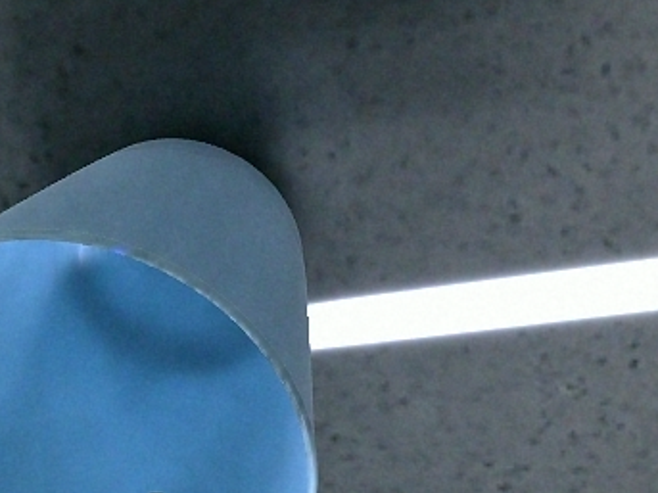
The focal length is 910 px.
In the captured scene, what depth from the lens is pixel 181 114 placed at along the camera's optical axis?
20.8 centimetres

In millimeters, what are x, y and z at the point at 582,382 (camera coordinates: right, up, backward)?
(62, -33, -227)

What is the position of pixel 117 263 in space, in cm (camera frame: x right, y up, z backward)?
(-5.1, -0.4, -21.9)

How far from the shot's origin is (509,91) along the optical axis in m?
0.201

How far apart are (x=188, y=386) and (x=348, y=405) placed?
0.042m

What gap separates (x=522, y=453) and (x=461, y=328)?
0.039 m

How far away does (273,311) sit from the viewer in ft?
0.477

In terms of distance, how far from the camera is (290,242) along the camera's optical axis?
0.617 ft

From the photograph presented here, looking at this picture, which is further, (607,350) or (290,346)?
(607,350)

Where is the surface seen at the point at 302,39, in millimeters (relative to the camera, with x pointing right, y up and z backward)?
(-6, 46, -199)

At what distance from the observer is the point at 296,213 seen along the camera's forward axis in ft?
0.706

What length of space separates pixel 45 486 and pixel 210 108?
0.089 meters

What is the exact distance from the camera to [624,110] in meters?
0.201

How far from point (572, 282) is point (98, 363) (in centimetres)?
11.4

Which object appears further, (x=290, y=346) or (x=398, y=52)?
(x=398, y=52)

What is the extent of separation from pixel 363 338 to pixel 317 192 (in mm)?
40

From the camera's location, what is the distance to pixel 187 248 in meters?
0.138

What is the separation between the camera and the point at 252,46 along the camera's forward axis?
7.89 inches

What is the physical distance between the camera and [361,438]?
0.782 ft

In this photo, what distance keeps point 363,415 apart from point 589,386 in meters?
0.056

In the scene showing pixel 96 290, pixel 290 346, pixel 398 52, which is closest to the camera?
pixel 290 346

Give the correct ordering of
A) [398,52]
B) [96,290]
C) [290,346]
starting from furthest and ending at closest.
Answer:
1. [96,290]
2. [398,52]
3. [290,346]
